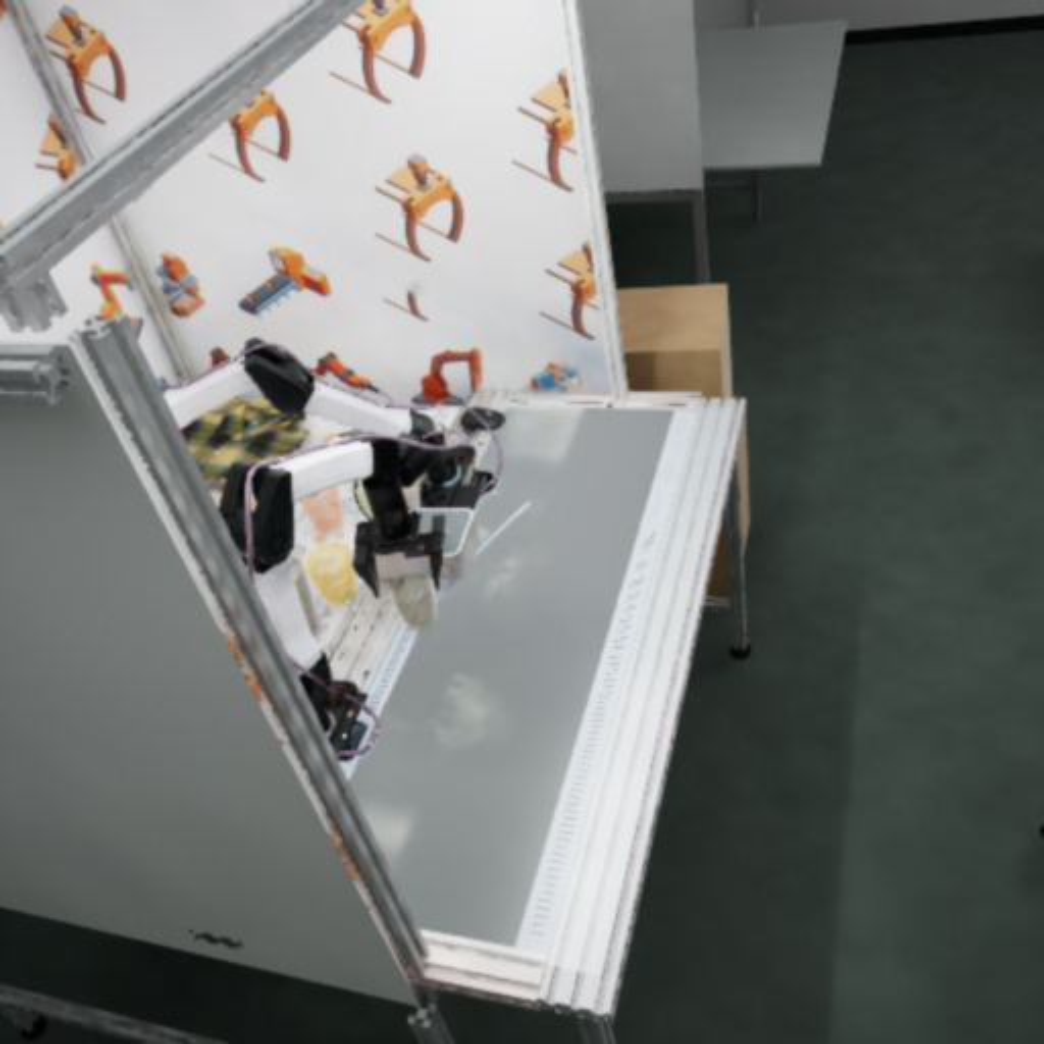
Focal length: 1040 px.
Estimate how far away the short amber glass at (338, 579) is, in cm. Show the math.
Physical size ≈ 11.5 cm
Edge pixels: (320, 544), (350, 603)
Size in the image = √((350 - 320)² + (603 - 544)²) = 66 px
Distance = focal length · physical size / size in the image = 1040 · 11.5 / 66 = 181.2 cm
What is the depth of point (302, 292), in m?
2.228
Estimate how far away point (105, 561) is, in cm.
86.4
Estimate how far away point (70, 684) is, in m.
1.028
